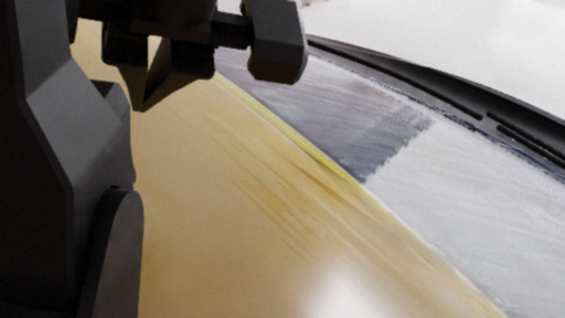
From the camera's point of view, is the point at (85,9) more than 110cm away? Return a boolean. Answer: false
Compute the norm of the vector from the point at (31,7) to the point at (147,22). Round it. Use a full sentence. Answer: In the real scene, the point at (31,7) and the point at (147,22) are separated by 25cm, point to point.
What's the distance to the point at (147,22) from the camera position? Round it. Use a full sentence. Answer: From where the picture was taken, the point at (147,22) is about 50cm away.
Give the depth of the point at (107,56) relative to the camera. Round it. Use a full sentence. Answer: The depth of the point at (107,56) is 52cm.
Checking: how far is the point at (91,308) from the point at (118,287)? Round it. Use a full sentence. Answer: In the real scene, the point at (91,308) and the point at (118,287) are separated by 2cm, point to point.
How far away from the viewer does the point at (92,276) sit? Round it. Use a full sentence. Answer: The point at (92,276) has a depth from the camera of 27cm.
